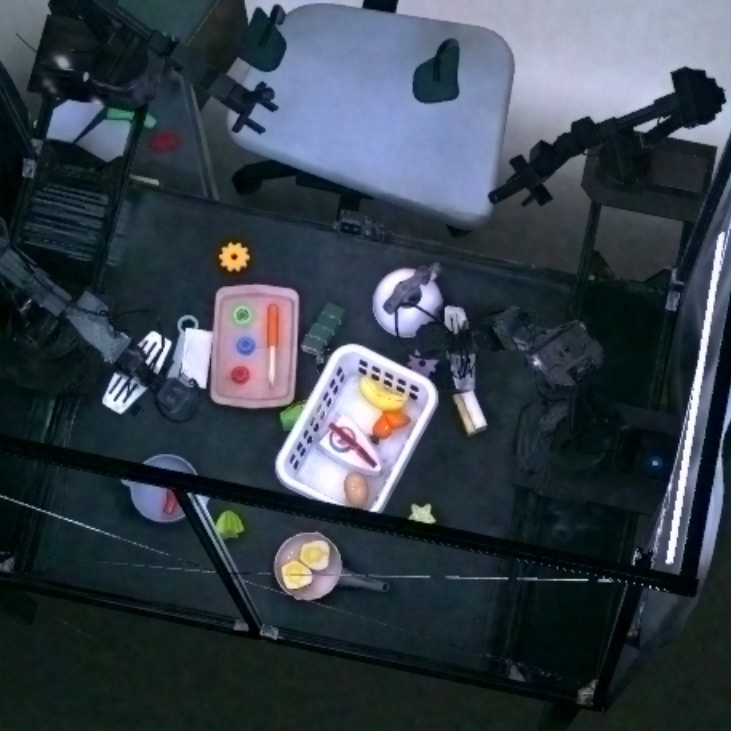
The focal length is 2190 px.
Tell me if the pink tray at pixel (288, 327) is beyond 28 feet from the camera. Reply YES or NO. NO
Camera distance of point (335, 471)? ~13 feet
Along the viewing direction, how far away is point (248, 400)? ~13 feet
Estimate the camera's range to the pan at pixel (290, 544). ~13 feet
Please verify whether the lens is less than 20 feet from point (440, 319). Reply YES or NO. YES
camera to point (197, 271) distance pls ~13 feet
